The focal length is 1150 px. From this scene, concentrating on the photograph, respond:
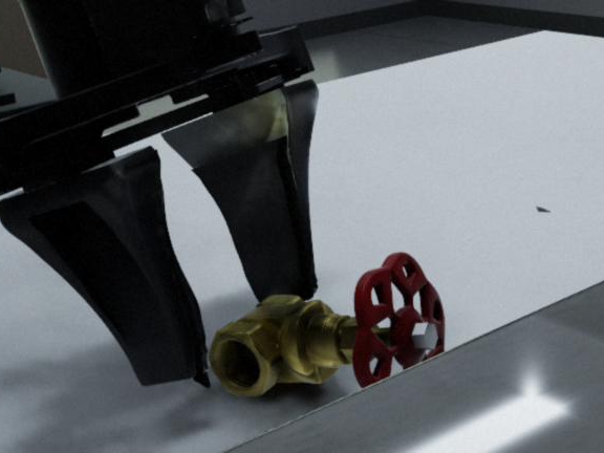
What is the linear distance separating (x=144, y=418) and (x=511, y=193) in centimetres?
25.3

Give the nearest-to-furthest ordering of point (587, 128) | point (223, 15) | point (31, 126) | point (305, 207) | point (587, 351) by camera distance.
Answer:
point (587, 351) → point (31, 126) → point (223, 15) → point (305, 207) → point (587, 128)

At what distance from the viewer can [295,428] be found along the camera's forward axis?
6.33 inches

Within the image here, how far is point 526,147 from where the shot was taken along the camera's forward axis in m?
0.62

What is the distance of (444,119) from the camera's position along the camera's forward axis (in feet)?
2.27

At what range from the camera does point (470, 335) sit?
40.5 centimetres

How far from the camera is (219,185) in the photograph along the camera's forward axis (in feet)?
1.33

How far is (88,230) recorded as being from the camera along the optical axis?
1.134 ft

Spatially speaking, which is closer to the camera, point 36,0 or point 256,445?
point 256,445

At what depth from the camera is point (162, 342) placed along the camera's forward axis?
1.130 feet

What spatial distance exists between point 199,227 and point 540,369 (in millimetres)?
368

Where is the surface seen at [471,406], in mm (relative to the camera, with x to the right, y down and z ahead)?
(24, 26, 164)

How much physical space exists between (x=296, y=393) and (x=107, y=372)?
2.69 inches

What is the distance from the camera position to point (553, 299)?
16.94 inches

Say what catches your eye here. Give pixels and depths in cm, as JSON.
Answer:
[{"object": "brass valve", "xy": [243, 361], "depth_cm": 38.1}]

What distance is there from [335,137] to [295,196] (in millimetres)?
277

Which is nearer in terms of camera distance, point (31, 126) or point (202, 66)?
point (31, 126)

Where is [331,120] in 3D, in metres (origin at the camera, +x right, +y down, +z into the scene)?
(0.018, -0.065, 0.704)
